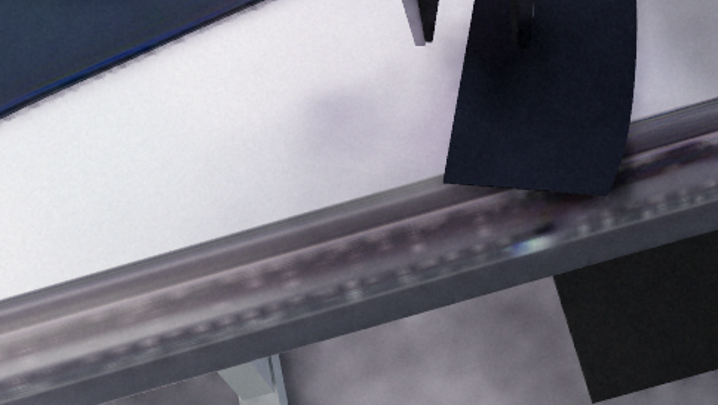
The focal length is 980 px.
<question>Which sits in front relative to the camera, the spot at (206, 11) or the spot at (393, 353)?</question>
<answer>spot at (206, 11)</answer>
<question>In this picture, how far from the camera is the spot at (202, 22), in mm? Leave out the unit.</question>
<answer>428</answer>
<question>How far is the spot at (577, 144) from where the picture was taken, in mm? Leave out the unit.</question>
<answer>368</answer>
